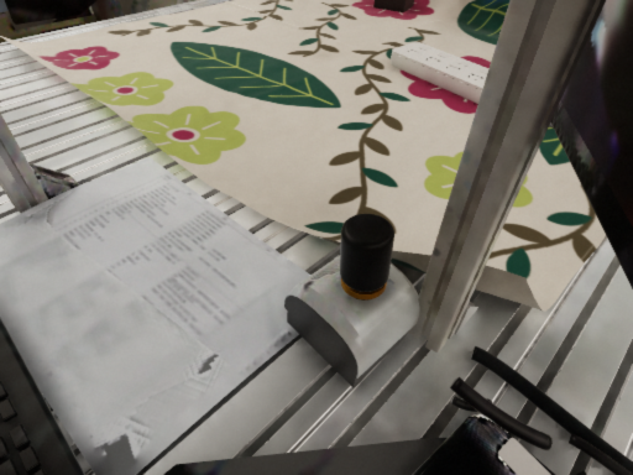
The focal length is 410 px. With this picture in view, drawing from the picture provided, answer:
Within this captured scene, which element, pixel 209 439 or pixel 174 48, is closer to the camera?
pixel 209 439

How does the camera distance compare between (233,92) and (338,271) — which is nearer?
(338,271)

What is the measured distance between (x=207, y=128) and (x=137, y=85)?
18.4 cm

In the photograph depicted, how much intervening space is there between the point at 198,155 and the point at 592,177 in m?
0.417

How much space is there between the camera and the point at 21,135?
21.08 inches

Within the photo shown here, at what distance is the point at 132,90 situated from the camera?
24.80 inches

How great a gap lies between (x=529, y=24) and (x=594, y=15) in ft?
0.076

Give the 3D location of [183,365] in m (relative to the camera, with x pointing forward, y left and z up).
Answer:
(0.305, 0.100, -0.096)

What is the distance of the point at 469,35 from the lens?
2.777 feet

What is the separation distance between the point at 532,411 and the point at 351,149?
349mm

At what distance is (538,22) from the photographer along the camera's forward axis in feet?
0.547

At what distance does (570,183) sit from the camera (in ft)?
1.574

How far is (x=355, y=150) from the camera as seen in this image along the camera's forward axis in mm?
520

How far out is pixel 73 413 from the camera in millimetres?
278

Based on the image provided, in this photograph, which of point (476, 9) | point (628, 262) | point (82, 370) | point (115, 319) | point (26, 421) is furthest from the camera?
point (476, 9)

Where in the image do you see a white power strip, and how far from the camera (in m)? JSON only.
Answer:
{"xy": [461, 81], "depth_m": 0.620}

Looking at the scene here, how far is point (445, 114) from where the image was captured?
596 mm

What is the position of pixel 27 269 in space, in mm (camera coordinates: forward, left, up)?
(368, 262, -29)
